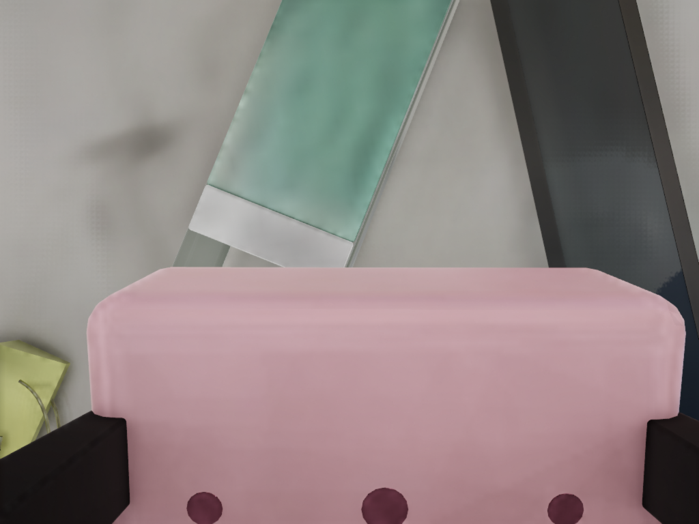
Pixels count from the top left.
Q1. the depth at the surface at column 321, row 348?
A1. 6.1 centimetres.

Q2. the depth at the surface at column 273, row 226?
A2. 14.8 centimetres.

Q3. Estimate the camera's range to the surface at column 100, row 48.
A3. 20.1 centimetres.

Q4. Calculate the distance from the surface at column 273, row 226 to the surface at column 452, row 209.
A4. 7.3 centimetres.

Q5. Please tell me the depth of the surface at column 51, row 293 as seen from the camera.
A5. 19.8 centimetres.

